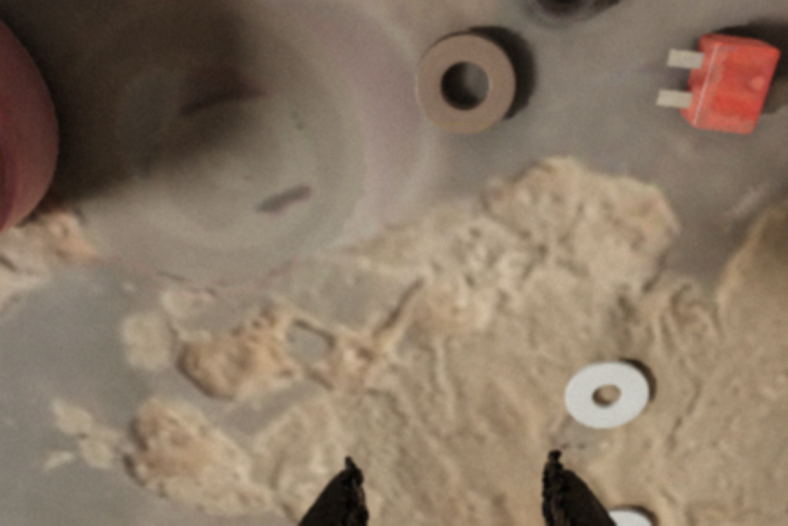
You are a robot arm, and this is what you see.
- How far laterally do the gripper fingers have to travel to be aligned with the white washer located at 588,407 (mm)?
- right: 42 millimeters
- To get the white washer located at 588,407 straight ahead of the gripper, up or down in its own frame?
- down
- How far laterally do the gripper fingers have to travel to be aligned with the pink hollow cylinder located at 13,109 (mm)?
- left: 99 millimeters
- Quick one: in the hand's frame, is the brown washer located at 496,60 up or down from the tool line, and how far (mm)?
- up: 72 millimeters
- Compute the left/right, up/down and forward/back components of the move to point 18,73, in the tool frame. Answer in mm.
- left: 101 millimeters, up: 70 millimeters, forward: 57 millimeters
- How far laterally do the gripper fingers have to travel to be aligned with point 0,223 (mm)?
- left: 108 millimeters
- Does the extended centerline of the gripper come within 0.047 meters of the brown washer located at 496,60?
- no
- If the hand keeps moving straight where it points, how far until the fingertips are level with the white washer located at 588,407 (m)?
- 0.065 meters
